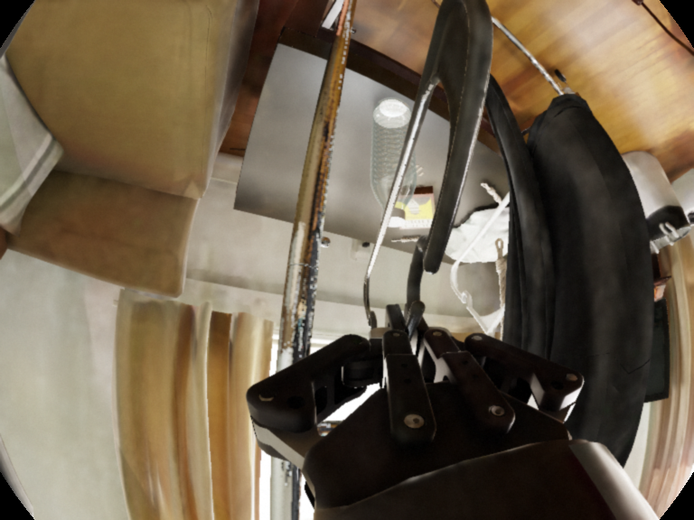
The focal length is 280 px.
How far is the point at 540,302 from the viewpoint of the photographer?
0.160m

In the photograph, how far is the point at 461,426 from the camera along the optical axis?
6.7 cm

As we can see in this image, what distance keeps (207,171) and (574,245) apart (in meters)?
0.752

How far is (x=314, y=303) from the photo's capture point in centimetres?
19.5

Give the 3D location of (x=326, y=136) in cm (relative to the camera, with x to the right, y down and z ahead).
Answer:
(-1.8, -10.9, 23.2)

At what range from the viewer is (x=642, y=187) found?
690mm

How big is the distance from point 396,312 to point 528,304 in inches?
4.31

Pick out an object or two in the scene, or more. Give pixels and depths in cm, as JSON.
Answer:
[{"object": "black hanger", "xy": [464, 45], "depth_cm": 6.0}, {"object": "clothes rack", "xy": [314, 201], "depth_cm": 21.0}]

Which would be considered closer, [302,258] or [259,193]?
[302,258]

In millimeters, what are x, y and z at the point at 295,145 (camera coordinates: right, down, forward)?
(-98, -216, 494)

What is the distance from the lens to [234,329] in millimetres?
812

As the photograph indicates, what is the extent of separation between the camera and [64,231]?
0.509m

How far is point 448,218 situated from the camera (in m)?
0.088

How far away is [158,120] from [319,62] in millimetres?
337

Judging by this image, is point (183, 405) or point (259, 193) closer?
point (259, 193)

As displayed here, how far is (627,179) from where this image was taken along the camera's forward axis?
103 millimetres

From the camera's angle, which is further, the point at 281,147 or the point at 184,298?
the point at 184,298

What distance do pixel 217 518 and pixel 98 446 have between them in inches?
22.71
